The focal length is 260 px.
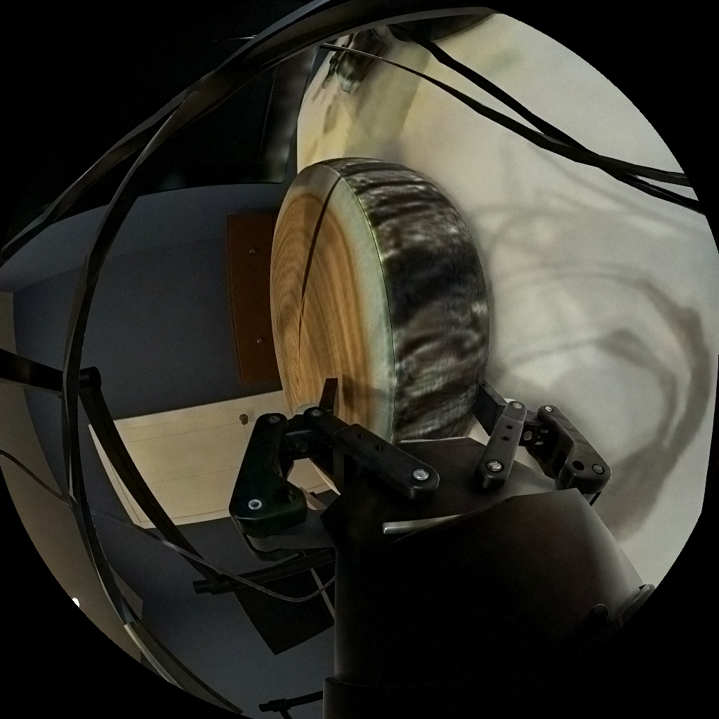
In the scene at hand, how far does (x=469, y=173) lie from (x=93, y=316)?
192.7 cm

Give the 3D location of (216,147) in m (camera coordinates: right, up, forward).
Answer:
(-0.100, 0.148, 0.117)

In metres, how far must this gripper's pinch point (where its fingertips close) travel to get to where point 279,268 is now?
0.21

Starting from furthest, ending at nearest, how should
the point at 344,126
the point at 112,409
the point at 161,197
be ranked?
the point at 112,409
the point at 161,197
the point at 344,126

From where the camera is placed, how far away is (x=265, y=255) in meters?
1.04

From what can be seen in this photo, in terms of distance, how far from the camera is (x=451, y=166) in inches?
5.64

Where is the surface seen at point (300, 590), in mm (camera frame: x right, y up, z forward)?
(-178, -692, 539)

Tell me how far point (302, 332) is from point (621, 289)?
0.23 meters

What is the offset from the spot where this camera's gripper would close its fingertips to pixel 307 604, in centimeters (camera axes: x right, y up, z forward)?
(-18.9, -74.0, 35.7)

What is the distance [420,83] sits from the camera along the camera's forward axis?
130mm

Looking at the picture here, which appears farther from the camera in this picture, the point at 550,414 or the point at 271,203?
the point at 271,203

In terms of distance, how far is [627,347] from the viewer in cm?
7.4

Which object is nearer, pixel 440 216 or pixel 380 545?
pixel 380 545

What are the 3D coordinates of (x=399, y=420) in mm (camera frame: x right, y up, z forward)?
(21, -32, 132)

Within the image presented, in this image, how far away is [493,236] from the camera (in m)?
0.13

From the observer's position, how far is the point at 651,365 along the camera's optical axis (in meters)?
0.06

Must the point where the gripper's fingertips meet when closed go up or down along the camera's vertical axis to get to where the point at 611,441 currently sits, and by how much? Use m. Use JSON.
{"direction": "down", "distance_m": 0.026}

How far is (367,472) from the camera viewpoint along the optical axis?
0.08m

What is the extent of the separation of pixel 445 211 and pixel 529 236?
0.05m

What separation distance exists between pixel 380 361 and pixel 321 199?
0.12 metres

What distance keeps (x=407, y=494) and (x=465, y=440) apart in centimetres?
4.1

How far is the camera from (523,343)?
5.16 inches

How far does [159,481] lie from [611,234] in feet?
6.98

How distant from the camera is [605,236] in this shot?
0.238ft

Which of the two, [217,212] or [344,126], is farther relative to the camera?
[217,212]

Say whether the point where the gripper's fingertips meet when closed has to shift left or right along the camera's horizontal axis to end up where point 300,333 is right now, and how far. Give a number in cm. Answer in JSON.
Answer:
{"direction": "left", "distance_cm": 8.5}

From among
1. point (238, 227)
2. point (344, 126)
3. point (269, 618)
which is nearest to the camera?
point (344, 126)
